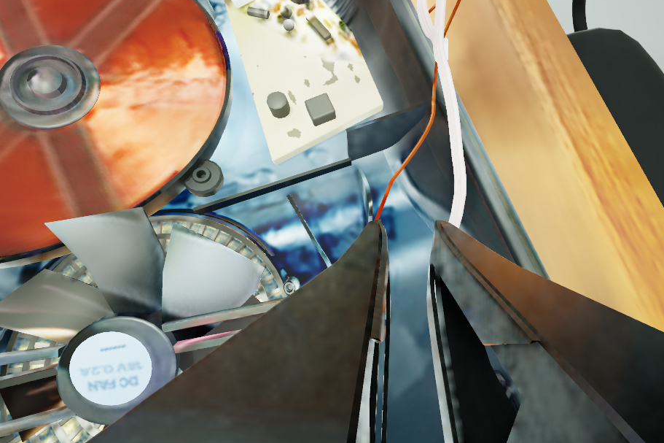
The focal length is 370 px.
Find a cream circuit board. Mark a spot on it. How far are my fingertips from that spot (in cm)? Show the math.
Where the fingertips would meet: pixel (405, 242), depth ≈ 10.1 cm
Cream circuit board: pixel (322, 66), depth ≈ 19.6 cm
Forward = object depth - fingertip depth = 19.6 - 10.1 = 9.5 cm
Right of the fingertips ≈ -3.6 cm
Down from the fingertips ≈ -8.4 cm
Distance = sqrt(forward^2 + right^2 + down^2) = sqrt(9.5^2 + (-3.6)^2 + (-8.4)^2) = 13.2 cm
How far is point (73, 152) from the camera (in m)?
0.15
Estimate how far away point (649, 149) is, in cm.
53.0
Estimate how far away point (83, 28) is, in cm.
17.0
